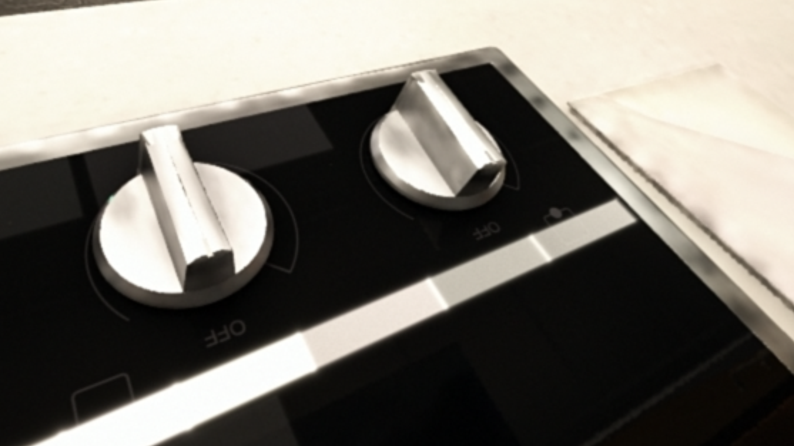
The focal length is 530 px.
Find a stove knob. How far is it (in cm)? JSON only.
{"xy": [188, 225], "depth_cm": 10.9}
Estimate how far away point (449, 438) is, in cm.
11.0
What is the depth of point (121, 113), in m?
0.161
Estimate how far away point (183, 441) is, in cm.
10.1
